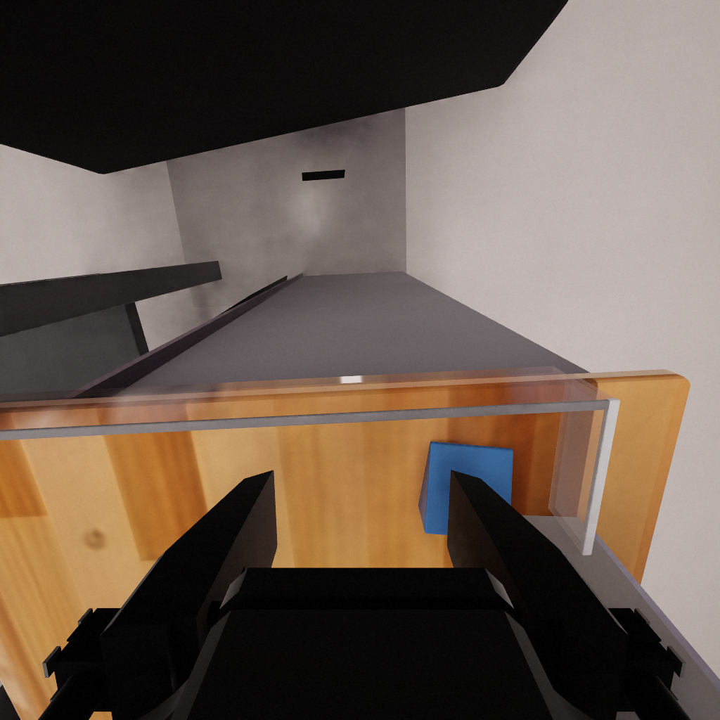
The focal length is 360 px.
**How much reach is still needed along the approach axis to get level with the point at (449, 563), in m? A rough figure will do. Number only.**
0.03

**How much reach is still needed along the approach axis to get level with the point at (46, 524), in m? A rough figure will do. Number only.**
0.03

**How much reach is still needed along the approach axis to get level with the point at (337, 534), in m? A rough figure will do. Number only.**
0.03

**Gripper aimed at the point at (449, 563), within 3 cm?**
No.

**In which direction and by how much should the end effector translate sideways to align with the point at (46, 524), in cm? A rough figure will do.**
left 12

